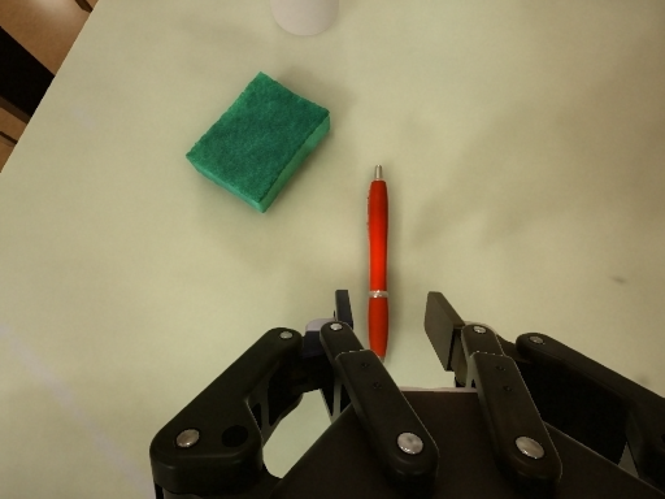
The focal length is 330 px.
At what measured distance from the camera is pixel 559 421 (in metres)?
0.110

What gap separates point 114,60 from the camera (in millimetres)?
250

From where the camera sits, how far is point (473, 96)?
0.815ft

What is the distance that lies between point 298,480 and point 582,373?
90mm

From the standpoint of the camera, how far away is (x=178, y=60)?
250 mm

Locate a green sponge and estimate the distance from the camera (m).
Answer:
(250, 137), 0.214 m

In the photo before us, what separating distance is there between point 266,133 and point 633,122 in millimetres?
270

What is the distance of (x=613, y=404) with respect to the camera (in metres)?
0.092

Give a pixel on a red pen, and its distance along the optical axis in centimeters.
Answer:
(379, 283), 20.5 centimeters

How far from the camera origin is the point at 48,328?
0.682 feet

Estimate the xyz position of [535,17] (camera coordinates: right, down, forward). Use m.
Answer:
(0.164, -0.187, 0.265)

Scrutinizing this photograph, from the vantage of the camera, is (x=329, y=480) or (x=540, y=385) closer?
(x=329, y=480)

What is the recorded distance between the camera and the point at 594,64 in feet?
0.841

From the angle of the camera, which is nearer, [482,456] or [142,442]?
[482,456]

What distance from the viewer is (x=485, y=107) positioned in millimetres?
247

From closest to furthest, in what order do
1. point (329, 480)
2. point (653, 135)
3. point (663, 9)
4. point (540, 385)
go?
point (329, 480) < point (540, 385) < point (653, 135) < point (663, 9)

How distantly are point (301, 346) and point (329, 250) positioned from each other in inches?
4.43

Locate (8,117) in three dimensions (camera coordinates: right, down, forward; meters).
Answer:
(-1.005, -0.409, 1.019)

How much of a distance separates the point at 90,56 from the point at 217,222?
16.8 centimetres
